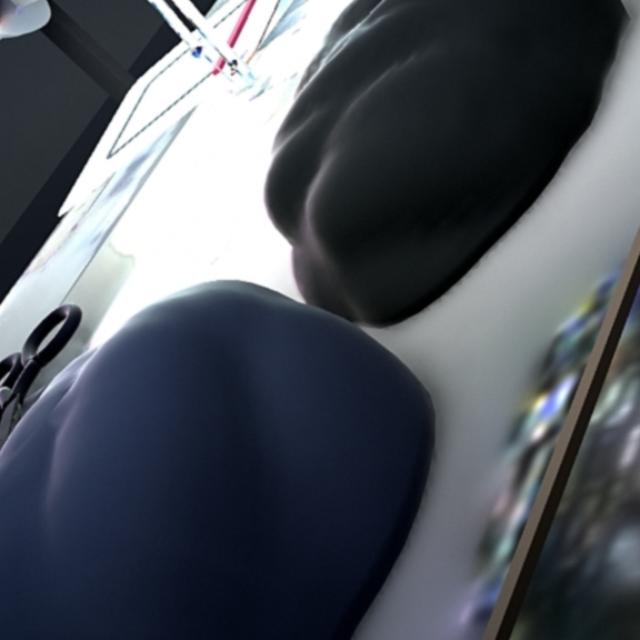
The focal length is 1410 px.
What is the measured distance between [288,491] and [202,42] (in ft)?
1.55

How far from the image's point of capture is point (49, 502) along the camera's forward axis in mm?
344

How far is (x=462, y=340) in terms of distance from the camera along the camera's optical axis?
0.40 metres

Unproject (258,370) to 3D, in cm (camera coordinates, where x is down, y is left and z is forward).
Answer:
(1.3, 1.6, 36.6)

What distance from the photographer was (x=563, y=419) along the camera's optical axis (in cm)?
33.4

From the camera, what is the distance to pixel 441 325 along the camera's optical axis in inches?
16.34

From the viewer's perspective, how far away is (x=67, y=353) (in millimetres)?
698

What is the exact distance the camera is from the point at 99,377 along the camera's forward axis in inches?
14.29

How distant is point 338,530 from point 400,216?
0.390 ft

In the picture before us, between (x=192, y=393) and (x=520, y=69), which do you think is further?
(x=520, y=69)

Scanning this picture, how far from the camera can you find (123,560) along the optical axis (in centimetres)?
32.3

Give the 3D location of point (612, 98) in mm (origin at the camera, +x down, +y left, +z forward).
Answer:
(-68, -90, 434)

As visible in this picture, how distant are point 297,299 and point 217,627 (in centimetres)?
21.0

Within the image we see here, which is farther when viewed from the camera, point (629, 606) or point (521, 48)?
point (521, 48)

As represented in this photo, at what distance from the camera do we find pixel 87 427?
350 mm

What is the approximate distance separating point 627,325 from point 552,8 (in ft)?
0.46

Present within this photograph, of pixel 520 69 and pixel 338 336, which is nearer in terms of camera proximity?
pixel 338 336

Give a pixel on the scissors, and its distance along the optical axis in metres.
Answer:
[16, 382], 0.665 metres
